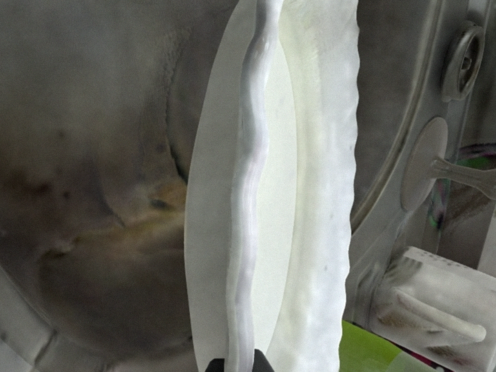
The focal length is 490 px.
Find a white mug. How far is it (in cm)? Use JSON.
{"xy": [446, 316], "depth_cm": 34.4}
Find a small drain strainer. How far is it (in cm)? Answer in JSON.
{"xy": [469, 53], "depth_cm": 38.8}
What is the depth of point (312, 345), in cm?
23.9
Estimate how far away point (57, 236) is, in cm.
26.5
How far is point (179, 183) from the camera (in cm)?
33.5
